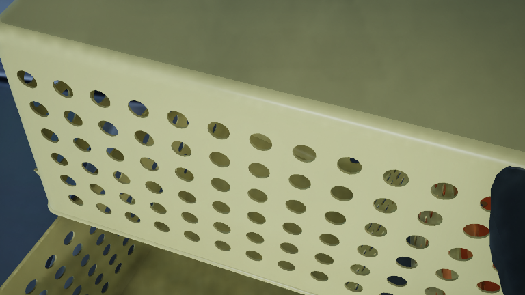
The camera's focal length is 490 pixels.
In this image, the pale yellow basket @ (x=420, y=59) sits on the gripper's right.
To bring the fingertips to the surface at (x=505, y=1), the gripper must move ten centimetres right, two centimetres up and twelve centimetres forward.
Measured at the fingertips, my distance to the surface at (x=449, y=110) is nine centimetres.
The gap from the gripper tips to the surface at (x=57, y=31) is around twelve centimetres.
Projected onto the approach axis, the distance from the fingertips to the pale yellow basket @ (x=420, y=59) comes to nine centimetres.
